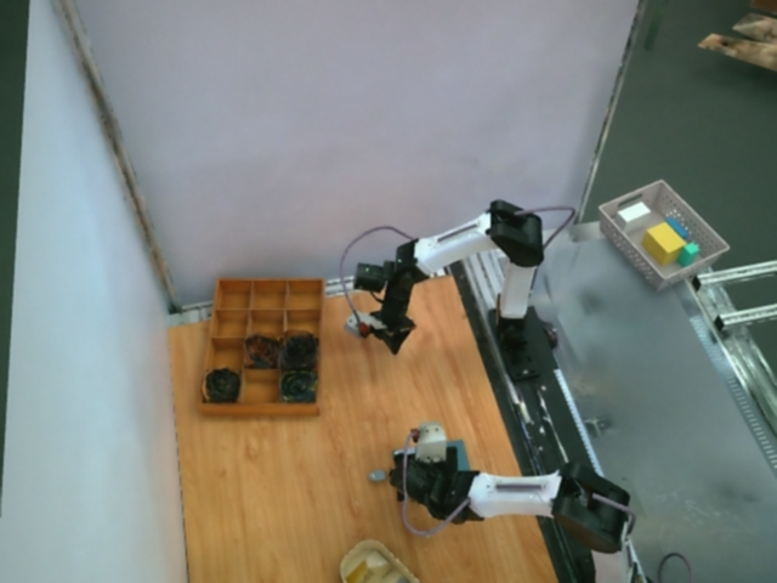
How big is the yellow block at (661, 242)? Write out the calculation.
Real size ≈ 10.1 cm
Edge pixels: (649, 229), (677, 258)
Size in pixels = √((677 - 649)² + (258 - 229)²) = 40 px
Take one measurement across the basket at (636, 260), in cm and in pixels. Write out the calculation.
Real size ≈ 26.5 cm
Edge pixels: (625, 195), (695, 273)
Size in pixels = √((695 - 625)² + (273 - 195)²) = 105 px
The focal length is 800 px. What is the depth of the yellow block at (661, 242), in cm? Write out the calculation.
Depth = focal length · real size / size in pixels = 800 · 10.1 / 40 = 202.0 cm
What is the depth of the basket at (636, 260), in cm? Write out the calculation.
Depth = focal length · real size / size in pixels = 800 · 26.5 / 105 = 201.9 cm
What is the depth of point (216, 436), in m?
1.736
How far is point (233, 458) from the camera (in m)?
1.707
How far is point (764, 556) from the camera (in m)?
1.595
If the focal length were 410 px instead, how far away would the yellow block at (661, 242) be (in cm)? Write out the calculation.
Depth = focal length · real size / size in pixels = 410 · 10.1 / 40 = 103.5 cm
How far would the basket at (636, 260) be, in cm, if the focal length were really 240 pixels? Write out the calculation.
Depth = focal length · real size / size in pixels = 240 · 26.5 / 105 = 60.6 cm
